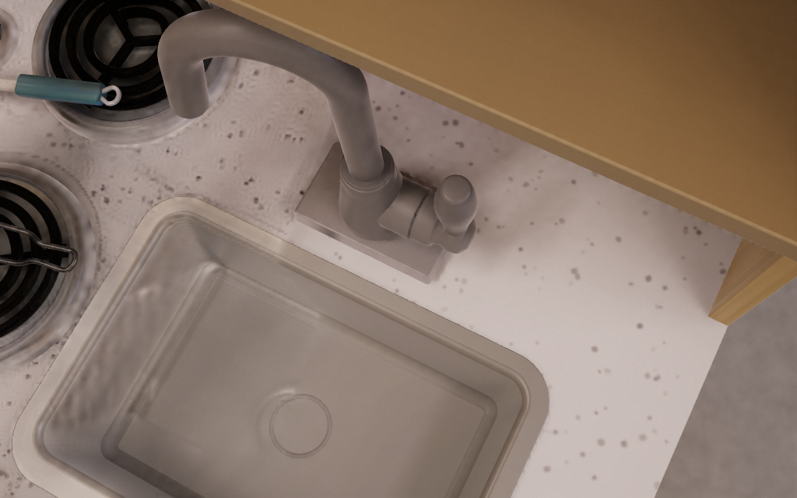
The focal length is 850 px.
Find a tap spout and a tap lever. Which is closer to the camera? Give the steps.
Tap spout: at (234, 40), depth ≈ 32.7 cm
Tap lever: at (451, 208), depth ≈ 40.8 cm
Depths: 32.7 < 40.8
Answer: tap spout
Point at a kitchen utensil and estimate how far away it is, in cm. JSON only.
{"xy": [96, 96], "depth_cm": 51.5}
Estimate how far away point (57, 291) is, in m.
0.503
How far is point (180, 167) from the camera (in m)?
0.531
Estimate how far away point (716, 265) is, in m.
0.489
